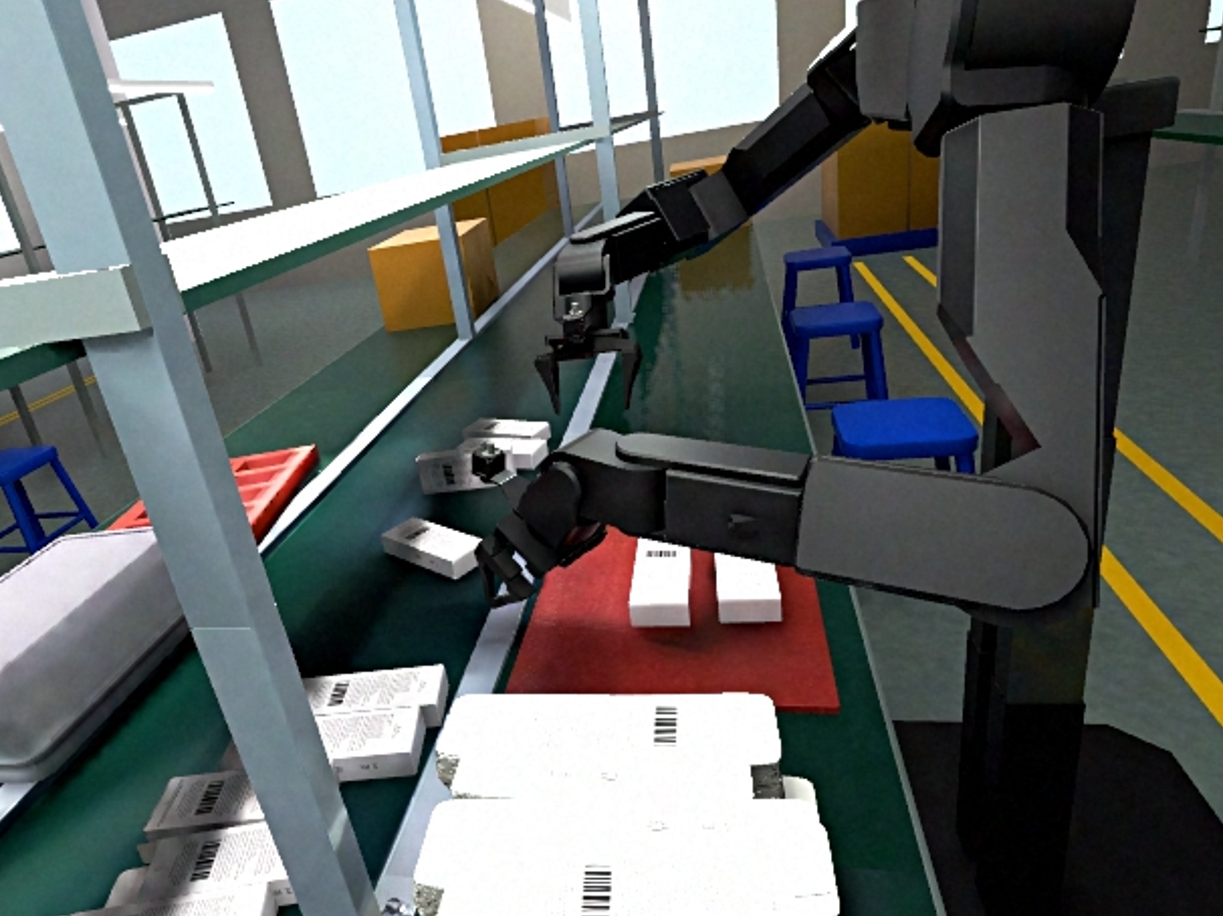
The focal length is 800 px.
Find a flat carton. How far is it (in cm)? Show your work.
Location: (566, 894)
Edges: (415, 879), (833, 879)
Span in the image = 833 - 415 = 418 px
Physical span: about 22.4 cm
Distance from the camera = focal length * physical span / span in the image = 800 * 22.4 / 418 = 42.9 cm
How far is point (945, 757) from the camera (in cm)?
130.3
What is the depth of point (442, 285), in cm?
247.3
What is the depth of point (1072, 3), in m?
0.508
